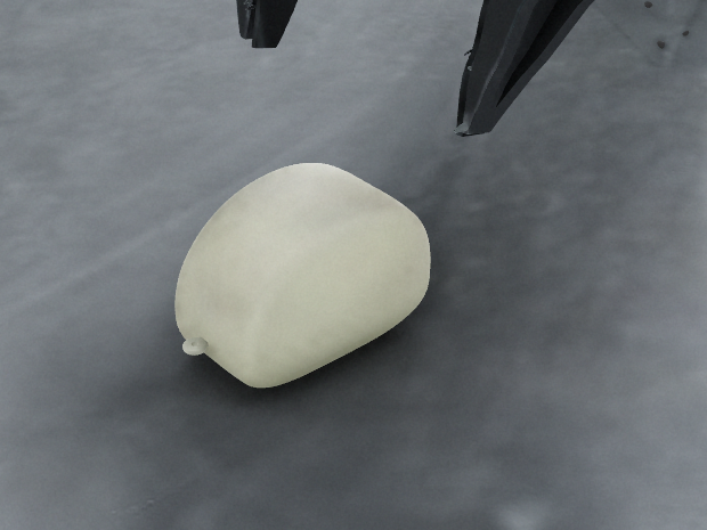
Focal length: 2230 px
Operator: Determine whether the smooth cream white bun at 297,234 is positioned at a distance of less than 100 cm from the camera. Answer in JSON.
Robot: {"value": true}
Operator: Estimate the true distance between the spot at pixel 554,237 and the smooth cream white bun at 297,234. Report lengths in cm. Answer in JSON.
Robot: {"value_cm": 10}
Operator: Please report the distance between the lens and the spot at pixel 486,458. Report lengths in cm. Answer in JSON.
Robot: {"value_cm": 53}
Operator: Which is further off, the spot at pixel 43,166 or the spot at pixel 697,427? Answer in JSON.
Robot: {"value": "spot at pixel 43,166"}
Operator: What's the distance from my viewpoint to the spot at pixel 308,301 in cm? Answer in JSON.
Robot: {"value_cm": 54}
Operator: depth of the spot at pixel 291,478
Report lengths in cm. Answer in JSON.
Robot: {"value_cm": 53}
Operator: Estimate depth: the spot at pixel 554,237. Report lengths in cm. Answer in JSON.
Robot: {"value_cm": 61}
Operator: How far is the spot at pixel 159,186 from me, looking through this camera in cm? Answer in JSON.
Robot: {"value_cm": 64}
